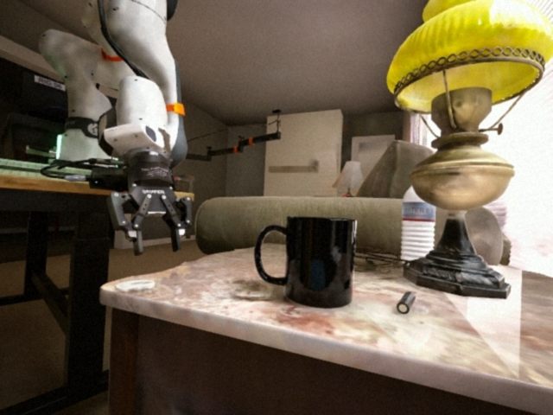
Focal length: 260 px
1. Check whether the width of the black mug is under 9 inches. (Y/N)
Y
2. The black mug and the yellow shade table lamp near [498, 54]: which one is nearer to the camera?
black mug
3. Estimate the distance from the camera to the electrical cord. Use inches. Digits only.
19.9
